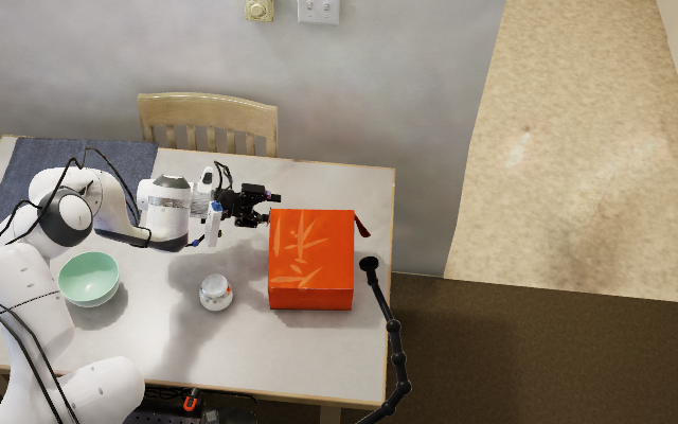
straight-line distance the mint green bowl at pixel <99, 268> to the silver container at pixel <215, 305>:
1 foot.
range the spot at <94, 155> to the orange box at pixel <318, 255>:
3 feet.
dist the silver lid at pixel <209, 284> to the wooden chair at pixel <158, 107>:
2 feet.
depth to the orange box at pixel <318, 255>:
6 feet.
